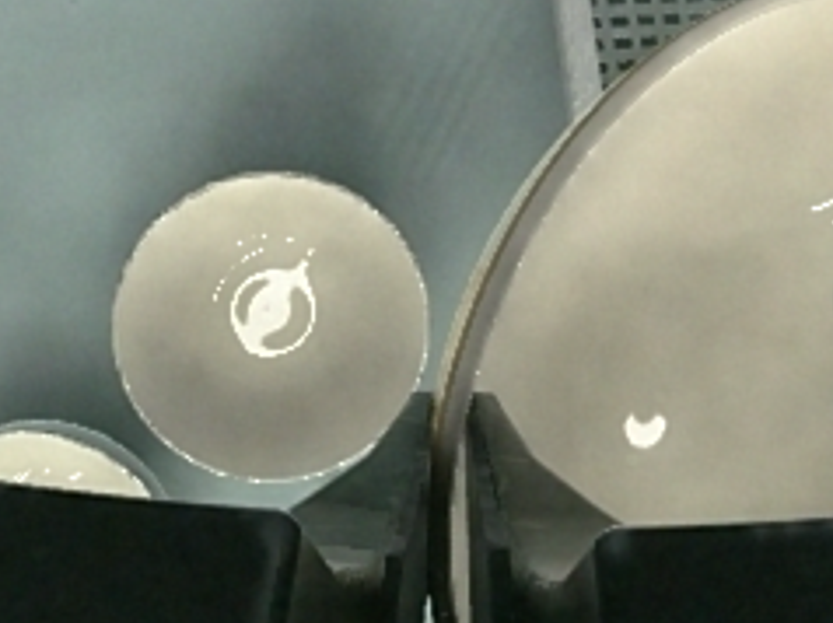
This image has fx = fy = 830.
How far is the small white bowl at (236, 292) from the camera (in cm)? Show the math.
Physical size: about 12.1 cm
Opposite edges: (112, 327), (429, 327)
Size in pixels = 429 - 112 = 317 px
Distance = focal length * physical size / size in pixels = 830 * 12.1 / 317 = 31.7 cm
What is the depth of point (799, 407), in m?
0.208
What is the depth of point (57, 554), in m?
0.033
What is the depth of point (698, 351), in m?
0.202
